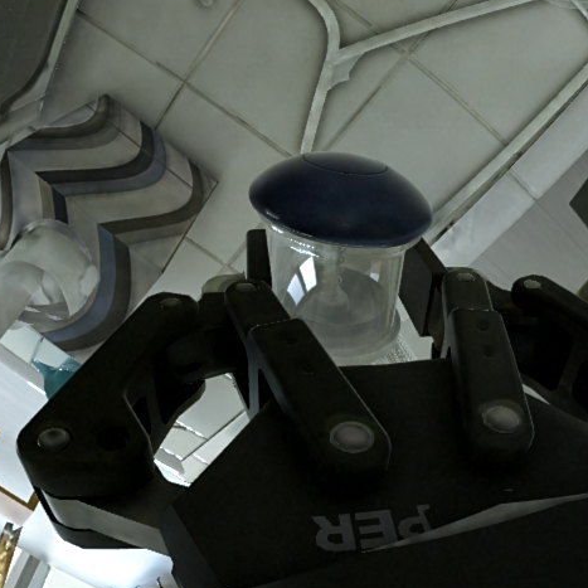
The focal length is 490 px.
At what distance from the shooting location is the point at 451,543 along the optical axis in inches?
1.50

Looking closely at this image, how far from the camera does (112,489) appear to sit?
0.07 metres

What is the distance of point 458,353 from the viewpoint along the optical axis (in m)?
0.09

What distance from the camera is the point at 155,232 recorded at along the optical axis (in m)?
0.28

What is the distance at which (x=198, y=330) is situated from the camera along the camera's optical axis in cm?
11.4

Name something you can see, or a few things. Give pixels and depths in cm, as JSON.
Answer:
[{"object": "tissue", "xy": [16, 282], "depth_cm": 25.2}, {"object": "striped package", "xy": [130, 184], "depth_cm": 28.7}, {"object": "plastic clothes hanger", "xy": [338, 69], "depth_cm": 30.4}]

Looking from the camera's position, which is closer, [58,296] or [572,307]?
[572,307]

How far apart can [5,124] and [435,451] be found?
333 mm

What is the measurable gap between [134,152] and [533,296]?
27.5 centimetres

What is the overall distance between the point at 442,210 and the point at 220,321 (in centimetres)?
27.8

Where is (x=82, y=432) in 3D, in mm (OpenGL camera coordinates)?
(-35, -24, -76)

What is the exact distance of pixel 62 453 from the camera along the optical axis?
0.07 meters

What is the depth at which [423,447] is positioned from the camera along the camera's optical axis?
7.9 cm

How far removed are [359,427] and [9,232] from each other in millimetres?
263

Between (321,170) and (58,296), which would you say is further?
(58,296)

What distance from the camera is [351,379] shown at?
0.10 metres

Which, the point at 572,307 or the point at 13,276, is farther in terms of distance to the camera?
the point at 13,276

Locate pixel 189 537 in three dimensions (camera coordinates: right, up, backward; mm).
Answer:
(-14, -35, -64)
